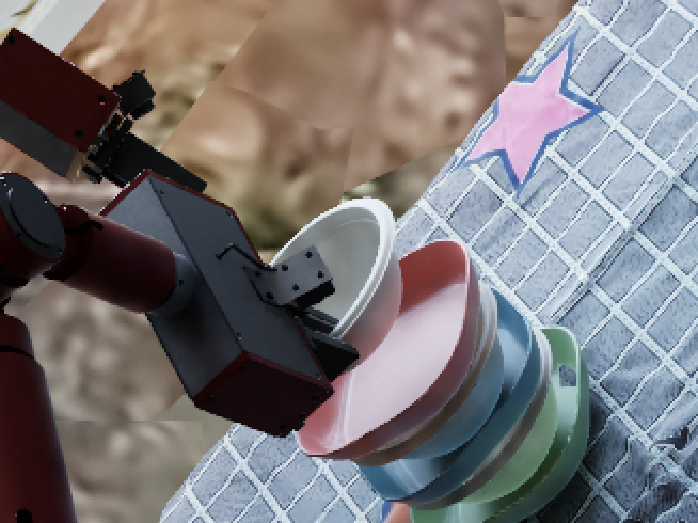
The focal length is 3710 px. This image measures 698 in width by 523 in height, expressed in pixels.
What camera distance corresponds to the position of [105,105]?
2.364 meters

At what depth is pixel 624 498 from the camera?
2252 mm

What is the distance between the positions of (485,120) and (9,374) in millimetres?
736

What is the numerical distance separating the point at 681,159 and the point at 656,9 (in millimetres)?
159

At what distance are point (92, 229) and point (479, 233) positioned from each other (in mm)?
572

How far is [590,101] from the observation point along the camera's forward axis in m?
2.539

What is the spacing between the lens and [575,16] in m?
2.606

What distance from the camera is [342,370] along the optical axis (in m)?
2.221

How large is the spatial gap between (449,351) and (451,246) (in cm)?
7.1

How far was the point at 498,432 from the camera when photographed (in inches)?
89.35

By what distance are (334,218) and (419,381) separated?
11.5 cm

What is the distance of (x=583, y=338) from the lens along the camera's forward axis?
7.821ft

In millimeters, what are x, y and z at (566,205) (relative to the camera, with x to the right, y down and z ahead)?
(146, -37, 2496)

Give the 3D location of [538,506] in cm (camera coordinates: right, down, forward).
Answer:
(11.8, 15.2, 229.6)

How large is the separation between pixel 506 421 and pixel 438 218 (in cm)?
34.6

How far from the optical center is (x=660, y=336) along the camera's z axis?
2.323 meters

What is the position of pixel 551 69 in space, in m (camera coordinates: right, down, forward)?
(0.141, -0.134, 2.590)

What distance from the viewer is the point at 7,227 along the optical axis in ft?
6.497
